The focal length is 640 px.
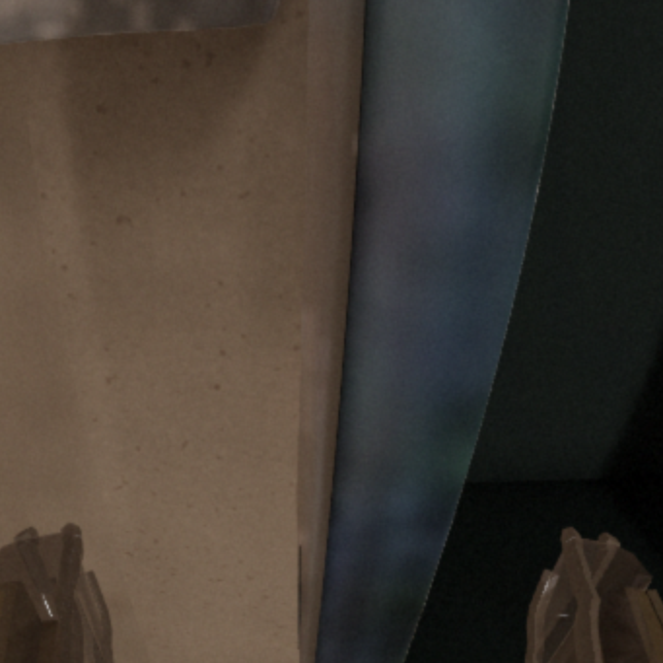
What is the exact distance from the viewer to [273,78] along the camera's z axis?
2.452ft

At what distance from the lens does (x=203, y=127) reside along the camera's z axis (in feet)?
2.547

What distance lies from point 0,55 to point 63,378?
1.726 ft

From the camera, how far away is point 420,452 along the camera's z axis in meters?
0.084

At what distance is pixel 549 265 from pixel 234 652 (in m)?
1.634

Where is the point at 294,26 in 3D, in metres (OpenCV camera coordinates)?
(-0.038, -0.365, 0.711)

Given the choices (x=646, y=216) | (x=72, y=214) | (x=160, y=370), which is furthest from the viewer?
(x=160, y=370)

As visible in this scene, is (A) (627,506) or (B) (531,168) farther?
(A) (627,506)

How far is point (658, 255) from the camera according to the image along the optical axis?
7.82 inches

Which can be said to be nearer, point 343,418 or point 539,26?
point 539,26

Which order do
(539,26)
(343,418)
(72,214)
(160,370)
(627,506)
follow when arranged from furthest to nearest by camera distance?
1. (160,370)
2. (72,214)
3. (627,506)
4. (343,418)
5. (539,26)

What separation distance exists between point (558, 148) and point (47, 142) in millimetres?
758

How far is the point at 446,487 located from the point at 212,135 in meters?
0.764

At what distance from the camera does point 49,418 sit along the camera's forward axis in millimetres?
1038

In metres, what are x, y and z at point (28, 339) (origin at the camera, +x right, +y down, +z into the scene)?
(-0.478, 0.005, 0.940)

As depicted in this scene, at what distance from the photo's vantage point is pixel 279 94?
2.491 feet

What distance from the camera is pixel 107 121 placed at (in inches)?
29.88

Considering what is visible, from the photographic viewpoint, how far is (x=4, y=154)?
76.6 cm

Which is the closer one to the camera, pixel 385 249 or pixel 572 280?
pixel 385 249

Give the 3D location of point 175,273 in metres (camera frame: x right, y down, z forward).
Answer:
(-0.220, -0.085, 0.895)

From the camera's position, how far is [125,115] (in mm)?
757

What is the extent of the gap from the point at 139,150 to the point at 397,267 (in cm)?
79.5

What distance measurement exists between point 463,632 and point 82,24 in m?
0.541
